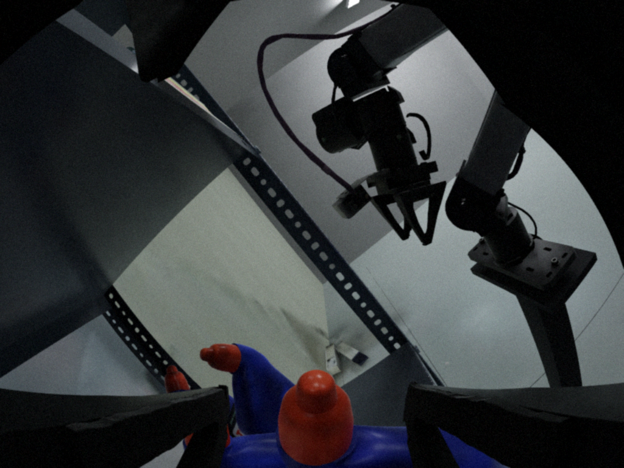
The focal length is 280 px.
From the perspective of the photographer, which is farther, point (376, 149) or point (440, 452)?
point (376, 149)

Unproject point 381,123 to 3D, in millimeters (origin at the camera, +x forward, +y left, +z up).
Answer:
(331, -87, 139)

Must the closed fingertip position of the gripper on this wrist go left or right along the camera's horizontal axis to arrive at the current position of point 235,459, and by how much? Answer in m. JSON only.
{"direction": "left", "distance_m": 0.052}

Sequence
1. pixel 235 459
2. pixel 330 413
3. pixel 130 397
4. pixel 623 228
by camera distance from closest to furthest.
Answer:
1. pixel 623 228
2. pixel 130 397
3. pixel 330 413
4. pixel 235 459

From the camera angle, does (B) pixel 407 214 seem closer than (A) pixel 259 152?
Yes

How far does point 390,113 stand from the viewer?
32.7 cm

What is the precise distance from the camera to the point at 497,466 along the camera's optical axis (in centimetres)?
8.2

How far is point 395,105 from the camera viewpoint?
329 millimetres

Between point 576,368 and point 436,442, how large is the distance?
0.593 meters

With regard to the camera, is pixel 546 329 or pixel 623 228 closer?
pixel 623 228

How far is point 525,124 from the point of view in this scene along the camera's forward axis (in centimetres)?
23.0

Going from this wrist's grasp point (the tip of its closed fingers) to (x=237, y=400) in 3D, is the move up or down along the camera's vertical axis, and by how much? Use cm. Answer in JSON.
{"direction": "down", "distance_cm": 12.1}

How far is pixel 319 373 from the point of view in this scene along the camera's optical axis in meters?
0.095

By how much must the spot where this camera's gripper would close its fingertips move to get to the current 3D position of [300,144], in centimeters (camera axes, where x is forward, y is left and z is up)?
(22.8, 1.5, 15.6)

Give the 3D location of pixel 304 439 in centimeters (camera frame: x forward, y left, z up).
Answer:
(8.4, 0.3, -7.5)

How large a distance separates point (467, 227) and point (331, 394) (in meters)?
0.305

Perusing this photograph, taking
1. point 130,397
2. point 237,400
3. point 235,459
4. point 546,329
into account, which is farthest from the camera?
point 546,329

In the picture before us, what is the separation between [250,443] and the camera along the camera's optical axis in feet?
0.503

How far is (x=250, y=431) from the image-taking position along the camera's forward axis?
23.7 cm

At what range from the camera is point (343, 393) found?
0.320 ft

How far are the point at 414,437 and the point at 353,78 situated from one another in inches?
13.42

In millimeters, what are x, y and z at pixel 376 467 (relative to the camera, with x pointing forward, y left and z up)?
(88, -27, -98)

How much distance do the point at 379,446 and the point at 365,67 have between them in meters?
0.356

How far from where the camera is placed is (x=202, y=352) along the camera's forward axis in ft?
0.861

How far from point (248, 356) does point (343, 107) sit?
0.339 meters

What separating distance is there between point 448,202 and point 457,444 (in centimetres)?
29.7

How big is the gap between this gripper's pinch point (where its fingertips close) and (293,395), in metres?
0.019
